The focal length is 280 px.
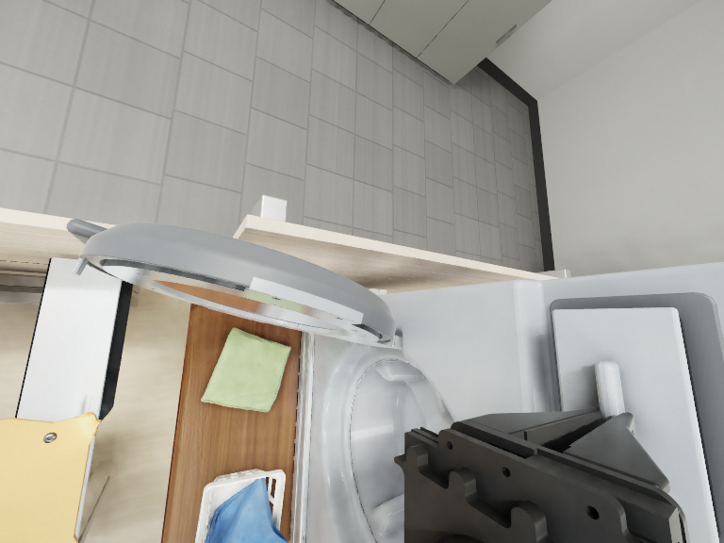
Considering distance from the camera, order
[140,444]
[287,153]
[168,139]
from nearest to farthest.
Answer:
[140,444]
[168,139]
[287,153]

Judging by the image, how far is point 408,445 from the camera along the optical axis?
11.1 cm

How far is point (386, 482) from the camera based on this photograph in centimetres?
39.7

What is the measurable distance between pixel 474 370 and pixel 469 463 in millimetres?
129

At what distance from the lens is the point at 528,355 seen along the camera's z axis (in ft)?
0.59

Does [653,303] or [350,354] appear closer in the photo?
[653,303]

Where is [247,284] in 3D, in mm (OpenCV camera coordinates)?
(-57, 6, 137)

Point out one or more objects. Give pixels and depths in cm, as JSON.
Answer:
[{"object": "white basket", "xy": [222, 483], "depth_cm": 34.5}, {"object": "green cloth", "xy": [264, 364], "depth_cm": 44.1}, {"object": "washing machine door", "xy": [119, 249], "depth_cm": 14.1}]

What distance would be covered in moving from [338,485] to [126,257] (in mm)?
398

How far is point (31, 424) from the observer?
0.25 meters

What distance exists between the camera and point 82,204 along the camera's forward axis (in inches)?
39.50

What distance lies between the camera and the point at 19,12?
0.98m

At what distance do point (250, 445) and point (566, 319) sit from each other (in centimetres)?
45.8

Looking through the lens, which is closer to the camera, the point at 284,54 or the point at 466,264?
the point at 466,264

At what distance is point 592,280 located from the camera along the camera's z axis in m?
0.17

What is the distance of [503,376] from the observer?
0.618 ft

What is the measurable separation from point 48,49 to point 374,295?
164.0 cm

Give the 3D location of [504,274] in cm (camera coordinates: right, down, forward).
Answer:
(18.6, 0.4, 35.9)
